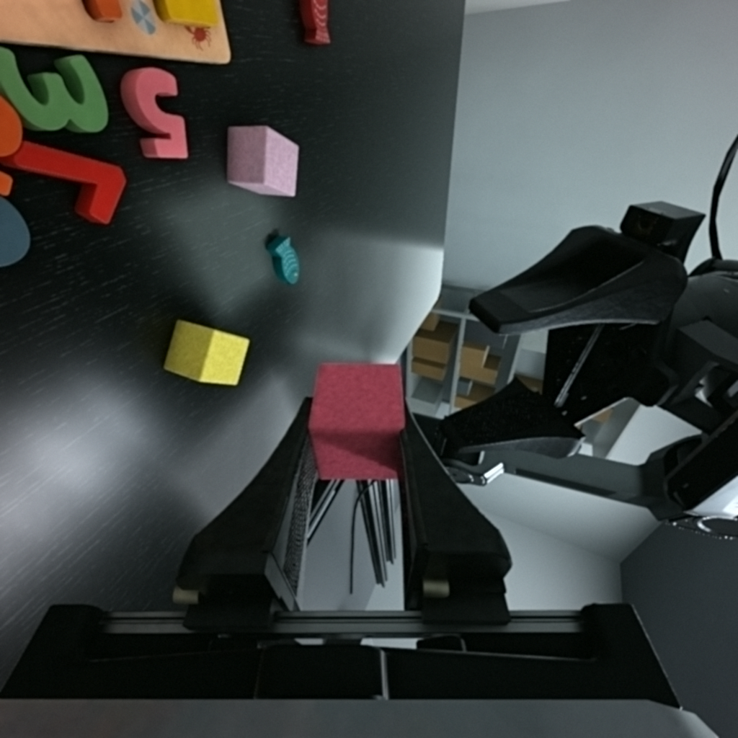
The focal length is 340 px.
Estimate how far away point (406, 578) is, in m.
0.104
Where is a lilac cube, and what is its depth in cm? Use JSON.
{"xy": [261, 150], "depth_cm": 22.1}
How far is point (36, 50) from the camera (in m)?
0.142
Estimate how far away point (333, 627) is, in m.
0.086
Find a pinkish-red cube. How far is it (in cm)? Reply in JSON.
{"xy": [345, 408], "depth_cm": 12.6}
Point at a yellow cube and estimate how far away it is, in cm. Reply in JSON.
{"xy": [225, 360], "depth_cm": 23.2}
